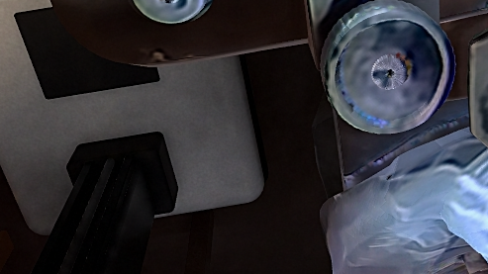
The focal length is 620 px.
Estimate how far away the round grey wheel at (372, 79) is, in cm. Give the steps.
Physical size ≈ 4.8 cm
Edge pixels: (338, 114), (433, 19)
Apparent size = √((433 - 338)² + (114 - 19)²) = 134 px
Depth = focal length · physical size / apparent size = 620 · 4.8 / 134 = 22.2 cm
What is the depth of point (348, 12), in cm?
23.1
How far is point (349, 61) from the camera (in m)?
0.23
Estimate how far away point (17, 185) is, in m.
1.16
